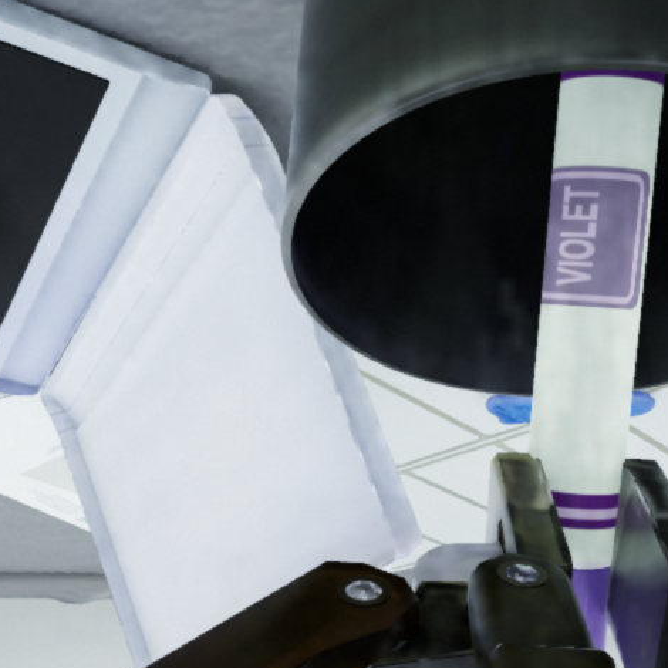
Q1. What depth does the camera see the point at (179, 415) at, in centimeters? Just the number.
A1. 35.3

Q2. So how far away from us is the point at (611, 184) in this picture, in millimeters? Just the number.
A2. 158

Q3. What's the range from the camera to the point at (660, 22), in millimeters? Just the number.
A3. 125

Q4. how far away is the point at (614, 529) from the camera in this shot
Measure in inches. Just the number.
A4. 6.4

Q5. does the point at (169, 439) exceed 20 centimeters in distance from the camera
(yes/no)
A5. Yes

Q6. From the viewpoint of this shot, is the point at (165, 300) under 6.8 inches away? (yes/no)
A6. No

